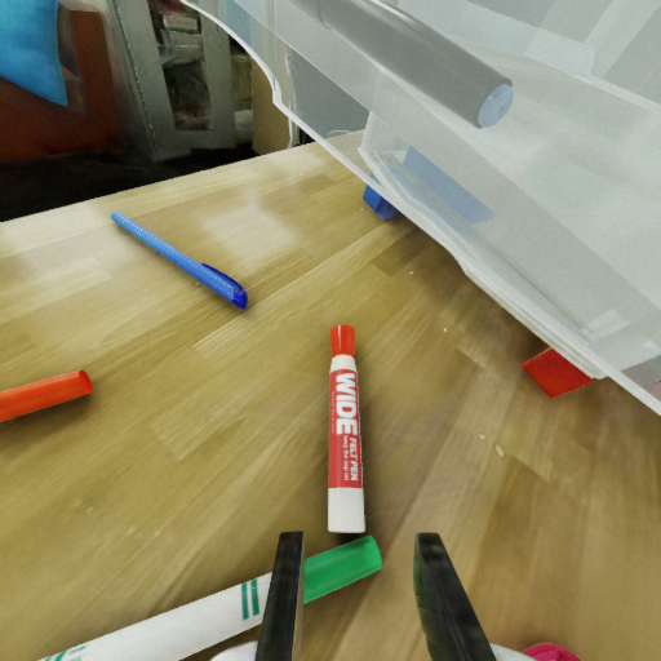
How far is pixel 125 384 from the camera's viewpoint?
6.03 inches

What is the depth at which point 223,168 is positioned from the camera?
0.297 metres

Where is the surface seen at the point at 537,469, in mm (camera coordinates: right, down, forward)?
(137, 92, 177)

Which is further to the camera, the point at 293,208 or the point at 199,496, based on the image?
the point at 293,208

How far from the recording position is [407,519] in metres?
0.145

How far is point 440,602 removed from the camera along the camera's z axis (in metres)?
0.063

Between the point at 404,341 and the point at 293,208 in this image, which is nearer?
the point at 404,341

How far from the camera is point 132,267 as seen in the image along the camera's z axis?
0.650 ft

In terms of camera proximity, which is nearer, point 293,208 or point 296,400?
point 296,400

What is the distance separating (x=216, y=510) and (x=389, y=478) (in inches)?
3.65

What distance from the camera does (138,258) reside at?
20.4cm

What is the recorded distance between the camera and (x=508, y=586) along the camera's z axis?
0.138m

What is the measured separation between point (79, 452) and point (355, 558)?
5.57 inches

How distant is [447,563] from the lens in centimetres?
7.3

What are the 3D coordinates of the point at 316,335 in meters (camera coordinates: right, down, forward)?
(-0.010, 0.003, 0.199)

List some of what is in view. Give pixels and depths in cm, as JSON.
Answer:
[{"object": "blue marker", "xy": [149, 239], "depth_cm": 20.5}]

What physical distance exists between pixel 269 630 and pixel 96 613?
10.1cm

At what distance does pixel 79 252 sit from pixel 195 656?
9.60 inches
